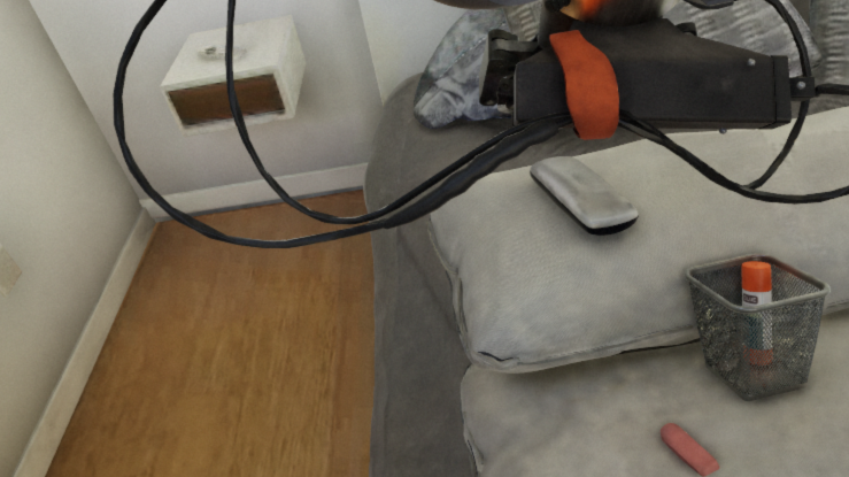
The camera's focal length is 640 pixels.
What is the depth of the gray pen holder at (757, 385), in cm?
62.6
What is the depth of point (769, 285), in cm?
65.6
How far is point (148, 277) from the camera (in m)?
2.038
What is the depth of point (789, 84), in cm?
33.2
